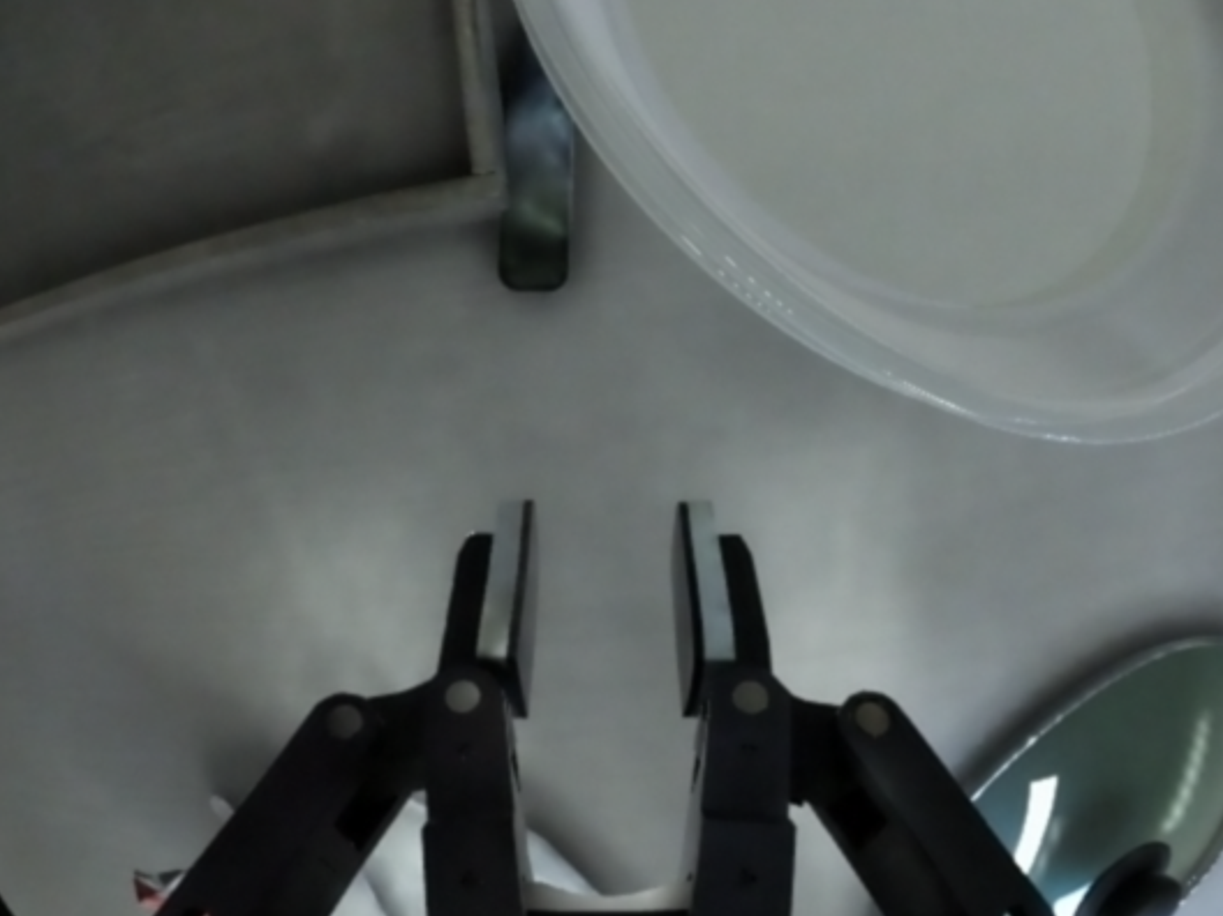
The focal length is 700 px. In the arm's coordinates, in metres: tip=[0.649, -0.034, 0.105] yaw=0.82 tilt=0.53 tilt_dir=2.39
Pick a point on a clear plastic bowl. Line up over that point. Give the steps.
Clear plastic bowl: at (1136, 200)
Spot straight below the gripper: (599, 458)
Gap right in the picture ≈ 0.172 m
Gap up in the picture ≈ 0.088 m
Picture right, in the arm's axes = (cos(yaw), sin(yaw)) = (cos(0.82), sin(0.82)) = (0.682, 0.731)
Picture up, in the arm's axes = (-sin(yaw), cos(yaw)) = (-0.731, 0.682)
Move = gap right × picture right + gap up × picture up = 0.172 × (0.682, 0.731) + 0.088 × (-0.731, 0.682) = (0.053, 0.186) m
Target = tip + move = (0.649, -0.034) + (0.053, 0.186) = (0.702, 0.152) m
Distance to move = √(0.053² + 0.186²) = 0.193 m
Lined up before moving (within 0.02 m)? 0.193 ≥ 0.02, so no
